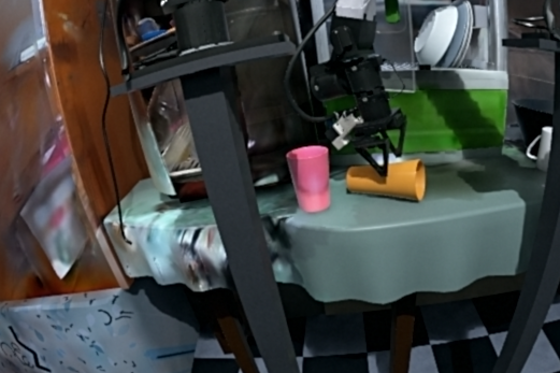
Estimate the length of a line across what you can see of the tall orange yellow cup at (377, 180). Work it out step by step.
Actual size ≈ 15.6 cm
Edges: (346, 180), (424, 180)
Size in the image = 424 − 346 = 78 px
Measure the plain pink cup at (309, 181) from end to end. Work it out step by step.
Actual size ≈ 12.6 cm
Edges: (306, 147), (312, 211)
Size in the image = √((312 − 306)² + (211 − 147)²) = 64 px
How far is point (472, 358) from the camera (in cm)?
117.5
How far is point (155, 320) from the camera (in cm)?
109.9
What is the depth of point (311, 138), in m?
0.699
